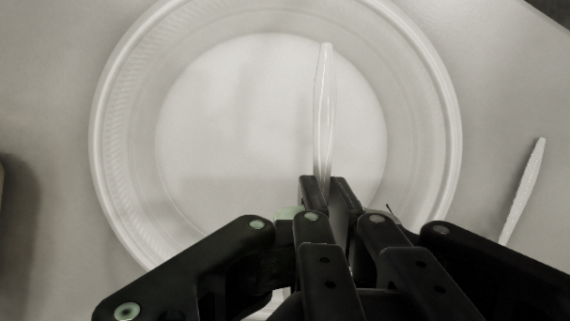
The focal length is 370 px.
Of the spot at (229, 207) and the spot at (321, 279), which has the smaller depth?
the spot at (321, 279)
Has the spot at (211, 86) got more than 50cm of space between it and the camera? (Y/N)
N
the depth at the spot at (180, 146), in cm?
24.4cm
Would the spot at (336, 256) be more than 20cm from the camera in this shot? (Y/N)
N
Range to the spot at (394, 145), in cm?
24.8cm
How far off is the spot at (244, 150) from whoever took this picture, in cm?
24.8cm
